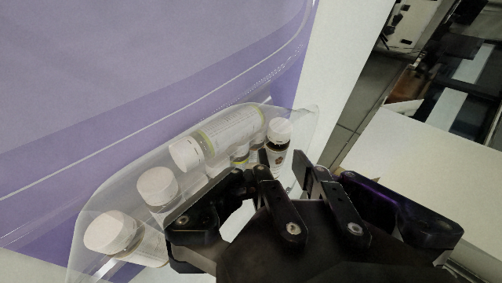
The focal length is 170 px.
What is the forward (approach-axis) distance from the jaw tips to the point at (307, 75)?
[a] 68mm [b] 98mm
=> [b]
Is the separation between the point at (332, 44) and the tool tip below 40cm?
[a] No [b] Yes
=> [b]
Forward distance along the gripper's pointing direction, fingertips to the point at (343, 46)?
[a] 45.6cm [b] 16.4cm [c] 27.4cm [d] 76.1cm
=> [b]
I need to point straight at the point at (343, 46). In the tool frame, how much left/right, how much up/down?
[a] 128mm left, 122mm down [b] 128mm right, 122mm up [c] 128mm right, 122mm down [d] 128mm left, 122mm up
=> [b]
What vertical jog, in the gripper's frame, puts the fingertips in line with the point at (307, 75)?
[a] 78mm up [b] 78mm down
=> [a]
